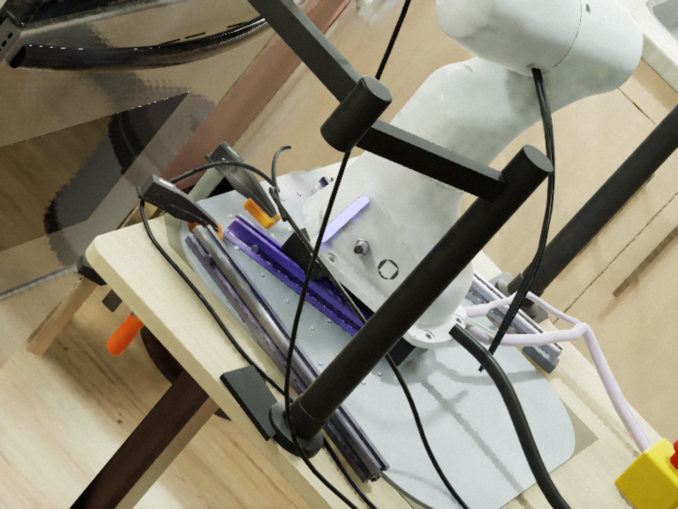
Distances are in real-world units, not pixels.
est. distance the spot at pixel <53, 66> to the spot at pixel <205, 318> = 35 centimeters
3D dist the spot at pixel <219, 328> to the spot at pixel <266, 422> = 13 centimeters
the spot at pixel <248, 364> z-depth = 226 centimeters
the spot at pixel <405, 419> depth estimate = 236 centimeters
measured distance the spot at pixel <248, 364> to the spot at pixel <462, 283> = 28 centimeters
the spot at pixel <53, 66> z-depth = 241 centimeters
